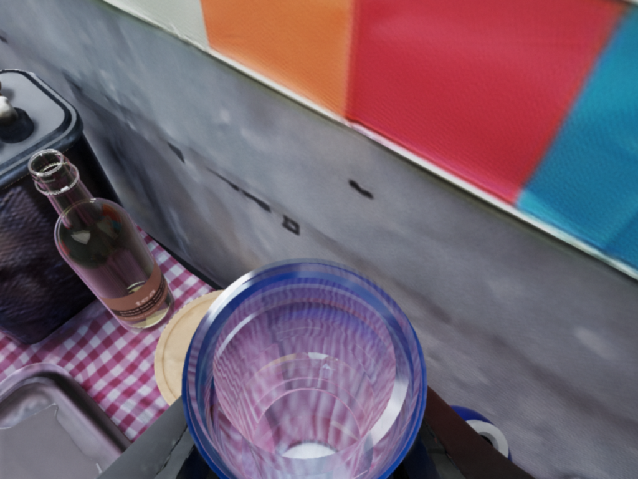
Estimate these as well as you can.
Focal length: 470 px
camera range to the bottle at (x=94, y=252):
0.429 m
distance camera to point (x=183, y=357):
0.521 m
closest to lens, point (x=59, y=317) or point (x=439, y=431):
Point (x=439, y=431)
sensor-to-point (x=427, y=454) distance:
0.061 m
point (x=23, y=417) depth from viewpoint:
0.519 m
